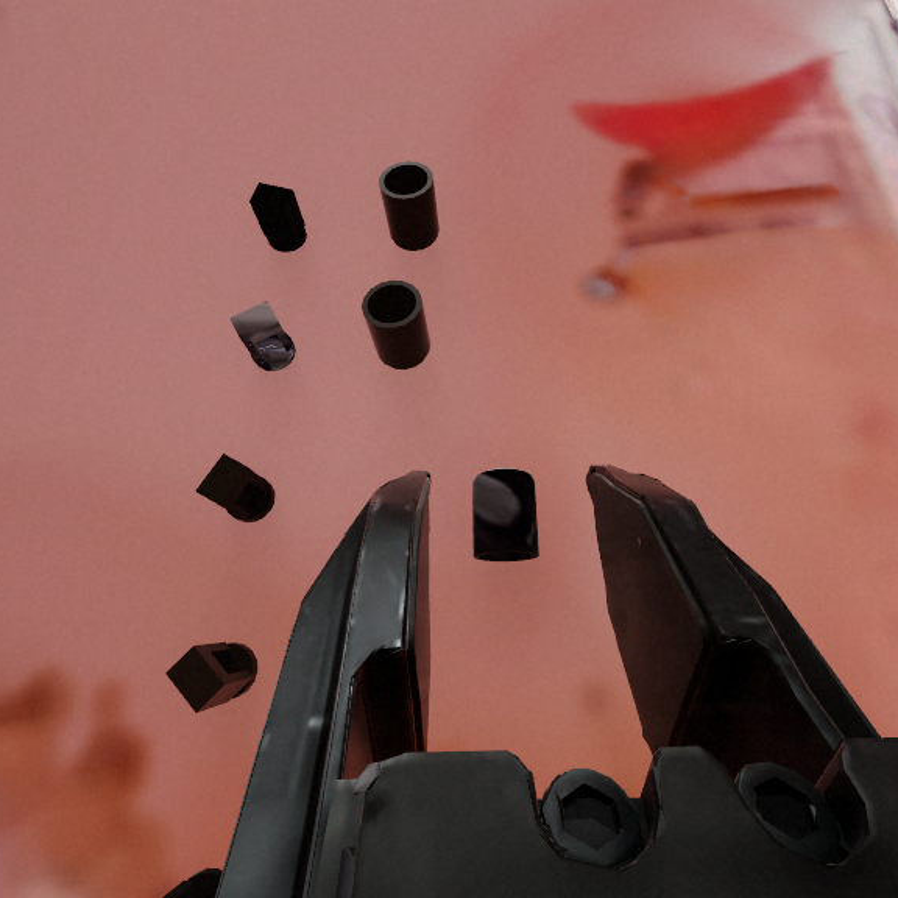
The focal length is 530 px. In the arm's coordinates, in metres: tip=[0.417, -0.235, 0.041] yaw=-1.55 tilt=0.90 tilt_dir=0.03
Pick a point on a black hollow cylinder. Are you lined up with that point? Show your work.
Black hollow cylinder: at (421, 231)
Going straight down, the gripper lands at: (503, 488)
Offset right in the image ≈ -0.019 m
Offset up in the image ≈ 0.076 m
Image right, in the arm's axes = (cos(yaw), sin(yaw)) = (cos(-1.55), sin(-1.55)) = (0.021, -1.000)
Image up, in the arm's axes = (-sin(yaw), cos(yaw)) = (1.000, 0.021)
Move = offset right × image right + offset up × image up = -0.019 × (0.021, -1.000) + 0.076 × (1.000, 0.021) = (0.076, 0.021) m
New position = tip + move = (0.417, -0.235) + (0.076, 0.021) = (0.493, -0.214) m
Length of the move = √(0.076² + 0.021²) = 0.079 m
Lined up (within 0.02 m)? 0.079 ≥ 0.02, so no
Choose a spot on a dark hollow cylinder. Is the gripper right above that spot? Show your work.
Dark hollow cylinder: at (392, 326)
Going straight down, the gripper lands at: (503, 488)
Offset right in the image ≈ -0.025 m
Offset up in the image ≈ 0.039 m
Image right, in the arm's axes = (cos(yaw), sin(yaw)) = (cos(-1.55), sin(-1.55)) = (0.021, -1.000)
Image up, in the arm's axes = (-sin(yaw), cos(yaw)) = (1.000, 0.021)
Move = offset right × image right + offset up × image up = -0.025 × (0.021, -1.000) + 0.039 × (1.000, 0.021) = (0.038, 0.026) m
New position = tip + move = (0.417, -0.235) + (0.038, 0.026) = (0.455, -0.209) m
Length of the move = √(0.038² + 0.026²) = 0.046 m
Lined up (within 0.02 m)? 0.046 ≥ 0.02, so no
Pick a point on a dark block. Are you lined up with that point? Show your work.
Dark block: at (234, 487)
Going straight down, the gripper lands at: (503, 488)
Offset right in the image ≈ -0.058 m
Offset up in the image ≈ 0.000 m
Image right, in the arm's axes = (cos(yaw), sin(yaw)) = (cos(-1.55), sin(-1.55)) = (0.021, -1.000)
Image up, in the arm's axes = (-sin(yaw), cos(yaw)) = (1.000, 0.021)
Move = offset right × image right + offset up × image up = -0.058 × (0.021, -1.000) + 0.000 × (1.000, 0.021) = (-0.001, 0.058) m
New position = tip + move = (0.417, -0.235) + (-0.001, 0.058) = (0.416, -0.177) m
Length of the move = √((-0.001)² + 0.058²) = 0.058 m
Lined up (within 0.02 m)? 0.058 ≥ 0.02, so no
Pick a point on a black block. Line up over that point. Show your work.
Black block: at (284, 220)
Going straight down, the gripper lands at: (503, 488)
Offset right in the image ≈ -0.057 m
Offset up in the image ≈ 0.078 m
Image right, in the arm's axes = (cos(yaw), sin(yaw)) = (cos(-1.55), sin(-1.55)) = (0.021, -1.000)
Image up, in the arm's axes = (-sin(yaw), cos(yaw)) = (1.000, 0.021)
Move = offset right × image right + offset up × image up = -0.057 × (0.021, -1.000) + 0.078 × (1.000, 0.021) = (0.077, 0.059) m
New position = tip + move = (0.417, -0.235) + (0.077, 0.059) = (0.494, -0.176) m
Length of the move = √(0.077² + 0.059²) = 0.097 m
Lined up already (within 0.02 m)? 0.097 ≥ 0.02, so no
